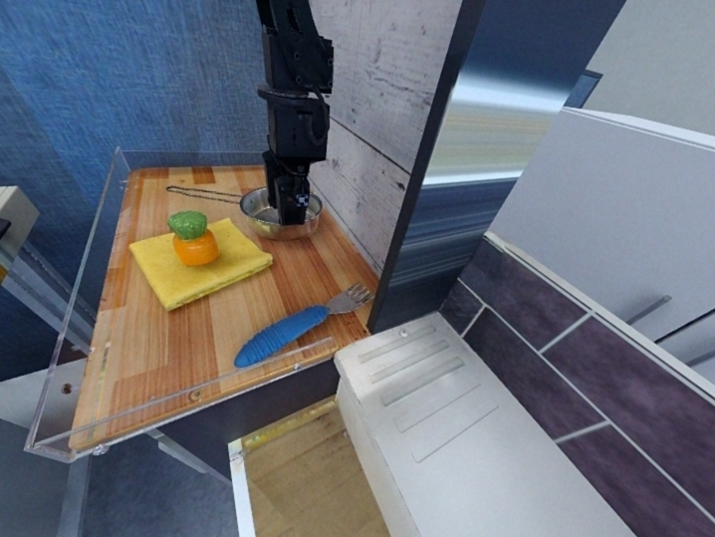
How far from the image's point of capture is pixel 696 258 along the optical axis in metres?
0.43

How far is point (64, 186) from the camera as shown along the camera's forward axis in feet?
1.33

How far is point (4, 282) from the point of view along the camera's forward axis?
0.34 metres

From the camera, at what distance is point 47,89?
0.34 metres

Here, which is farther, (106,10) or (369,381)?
(106,10)

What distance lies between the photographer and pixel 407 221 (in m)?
0.15

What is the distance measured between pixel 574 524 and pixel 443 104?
0.25m

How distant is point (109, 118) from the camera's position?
0.38 meters

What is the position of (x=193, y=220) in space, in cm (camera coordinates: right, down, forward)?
(-15.1, -4.2, 22.5)

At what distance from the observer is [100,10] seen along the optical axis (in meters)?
0.32

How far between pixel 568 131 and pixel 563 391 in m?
0.63

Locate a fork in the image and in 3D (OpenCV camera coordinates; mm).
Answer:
[310,318], at (-41, 44, 210)

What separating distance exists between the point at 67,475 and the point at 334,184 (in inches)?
24.14

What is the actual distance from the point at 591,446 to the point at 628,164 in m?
0.58

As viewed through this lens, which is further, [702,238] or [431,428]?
[702,238]

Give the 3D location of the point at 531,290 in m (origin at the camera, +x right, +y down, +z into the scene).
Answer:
(0.122, 0.016, 0.172)

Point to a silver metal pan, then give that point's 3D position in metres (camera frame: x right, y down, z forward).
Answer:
(267,218), at (-0.124, -0.066, 0.336)

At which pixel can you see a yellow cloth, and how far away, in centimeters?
(197, 283), 22.7 centimeters

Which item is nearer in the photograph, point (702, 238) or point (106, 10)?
point (106, 10)

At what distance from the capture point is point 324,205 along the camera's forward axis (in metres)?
0.39
